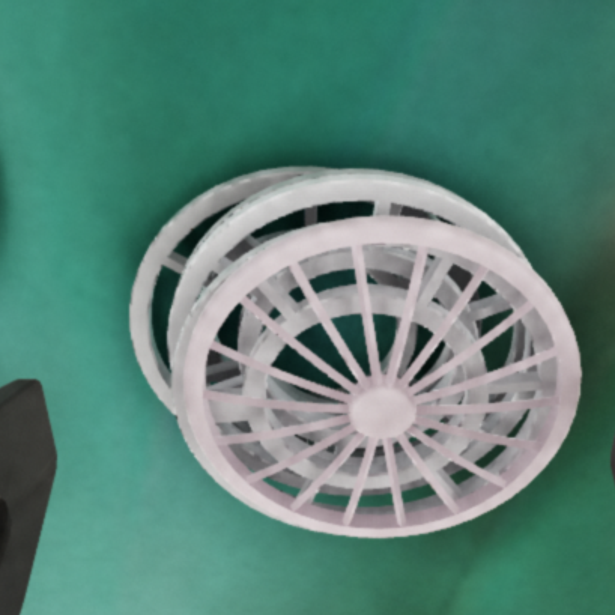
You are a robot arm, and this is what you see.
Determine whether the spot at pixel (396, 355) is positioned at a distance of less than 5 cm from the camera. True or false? false
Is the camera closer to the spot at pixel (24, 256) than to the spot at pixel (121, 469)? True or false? true
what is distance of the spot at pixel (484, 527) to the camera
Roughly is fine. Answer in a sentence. It's 15 cm away.
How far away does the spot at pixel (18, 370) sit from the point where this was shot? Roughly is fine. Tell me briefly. 13 cm from the camera.
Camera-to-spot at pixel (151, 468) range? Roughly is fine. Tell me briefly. About 14 cm from the camera.
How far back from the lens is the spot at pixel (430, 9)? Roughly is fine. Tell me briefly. Looks like 10 cm.
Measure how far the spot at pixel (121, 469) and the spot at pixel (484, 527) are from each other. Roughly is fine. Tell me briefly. Best guess: 7 cm.
